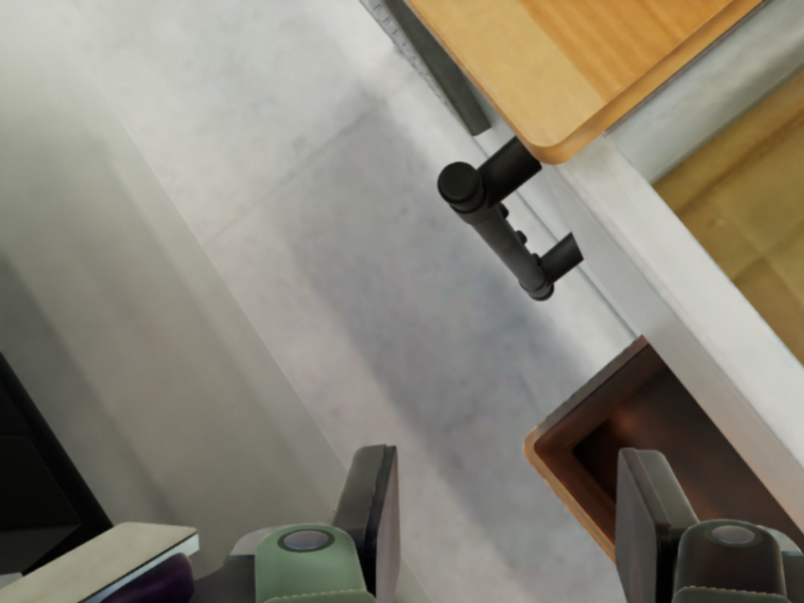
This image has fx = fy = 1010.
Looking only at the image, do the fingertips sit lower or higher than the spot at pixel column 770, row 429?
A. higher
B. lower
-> B
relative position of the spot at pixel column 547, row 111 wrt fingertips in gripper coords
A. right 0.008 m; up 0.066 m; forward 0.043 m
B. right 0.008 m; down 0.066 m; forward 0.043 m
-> A
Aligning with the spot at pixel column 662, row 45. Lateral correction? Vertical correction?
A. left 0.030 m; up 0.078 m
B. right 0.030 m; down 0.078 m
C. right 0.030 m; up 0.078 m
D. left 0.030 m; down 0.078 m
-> C
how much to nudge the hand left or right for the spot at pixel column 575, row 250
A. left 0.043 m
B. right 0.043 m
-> B
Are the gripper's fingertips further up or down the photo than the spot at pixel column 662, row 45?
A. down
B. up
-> A
